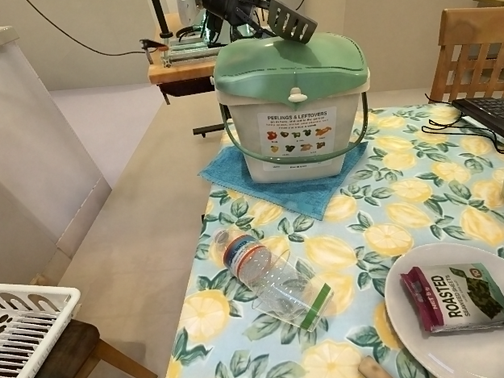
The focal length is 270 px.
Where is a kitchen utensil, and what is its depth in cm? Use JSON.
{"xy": [289, 24], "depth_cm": 39.2}
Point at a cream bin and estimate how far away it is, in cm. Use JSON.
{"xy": [307, 115], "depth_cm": 47.5}
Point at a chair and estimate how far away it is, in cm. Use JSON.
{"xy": [82, 341], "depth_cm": 69.3}
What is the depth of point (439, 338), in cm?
35.3
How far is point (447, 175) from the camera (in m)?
0.587
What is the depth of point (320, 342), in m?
0.362
